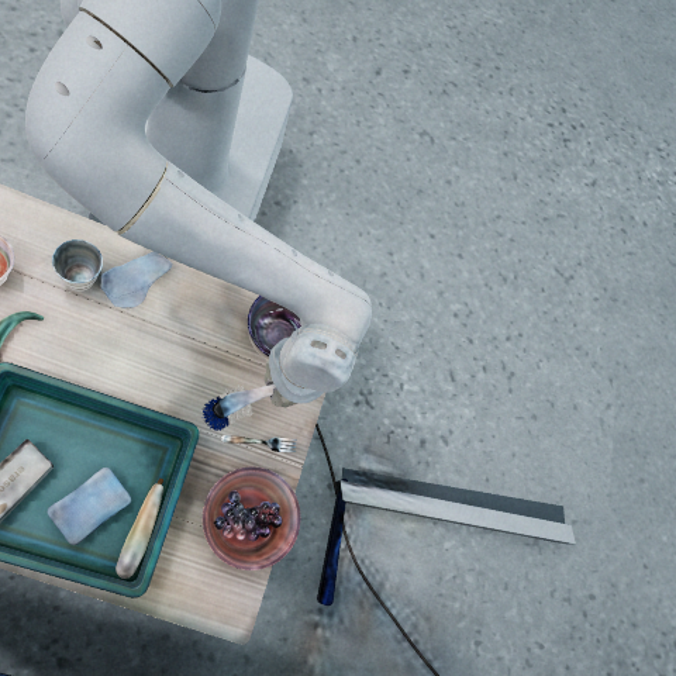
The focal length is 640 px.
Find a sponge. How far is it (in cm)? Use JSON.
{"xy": [104, 486], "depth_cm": 99.8}
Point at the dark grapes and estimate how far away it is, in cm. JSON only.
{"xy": [237, 521], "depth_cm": 102.1}
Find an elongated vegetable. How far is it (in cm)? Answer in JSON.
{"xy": [148, 517], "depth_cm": 99.9}
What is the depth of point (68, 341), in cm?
108.1
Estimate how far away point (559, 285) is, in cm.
198.6
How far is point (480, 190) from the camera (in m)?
2.017
